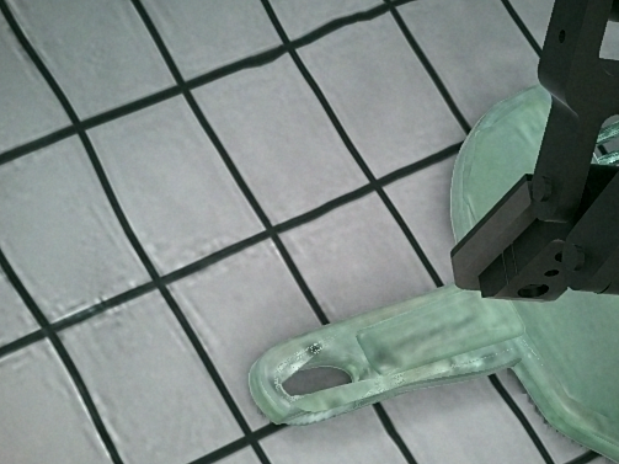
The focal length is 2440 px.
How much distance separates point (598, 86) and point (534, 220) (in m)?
0.036

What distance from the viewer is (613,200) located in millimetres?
438

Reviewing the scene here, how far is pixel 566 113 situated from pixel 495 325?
21.1cm

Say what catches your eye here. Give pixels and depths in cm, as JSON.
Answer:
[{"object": "green hand brush", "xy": [595, 382], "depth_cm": 66.9}]

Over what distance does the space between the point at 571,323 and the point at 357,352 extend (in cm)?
6.7

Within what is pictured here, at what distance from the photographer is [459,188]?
68.4cm

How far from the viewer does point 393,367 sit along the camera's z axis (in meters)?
0.644

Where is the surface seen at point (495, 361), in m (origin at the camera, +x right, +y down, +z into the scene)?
(0.050, 0.035, 0.661)

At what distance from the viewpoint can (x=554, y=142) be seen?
1.507 feet

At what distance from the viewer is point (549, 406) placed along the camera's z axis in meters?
0.666

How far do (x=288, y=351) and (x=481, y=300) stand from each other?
0.061 metres

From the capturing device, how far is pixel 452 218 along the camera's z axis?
2.246ft

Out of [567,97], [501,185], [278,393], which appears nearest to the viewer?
[567,97]

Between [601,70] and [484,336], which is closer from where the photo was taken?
[601,70]

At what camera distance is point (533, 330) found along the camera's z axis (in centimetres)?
66.9

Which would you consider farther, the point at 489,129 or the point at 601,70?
the point at 489,129

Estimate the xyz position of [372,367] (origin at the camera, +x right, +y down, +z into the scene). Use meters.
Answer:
(0.017, 0.036, 0.644)

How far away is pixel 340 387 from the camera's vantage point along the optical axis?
2.090 ft
